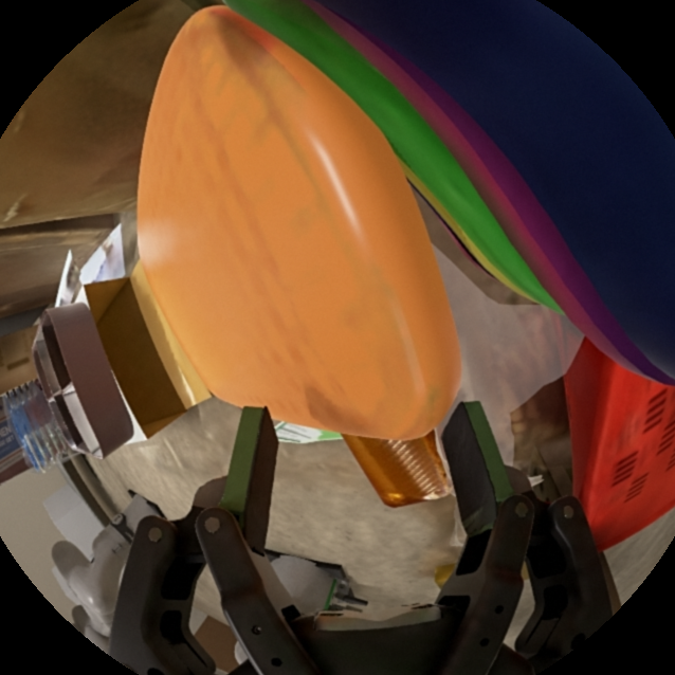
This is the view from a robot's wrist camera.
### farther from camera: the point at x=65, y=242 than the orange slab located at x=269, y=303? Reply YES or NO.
YES

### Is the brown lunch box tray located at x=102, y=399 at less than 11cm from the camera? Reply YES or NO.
NO

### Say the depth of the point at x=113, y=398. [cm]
24.7

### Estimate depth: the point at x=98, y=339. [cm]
24.4

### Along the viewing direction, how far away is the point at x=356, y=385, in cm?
8.4

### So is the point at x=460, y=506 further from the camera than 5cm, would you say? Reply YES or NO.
YES

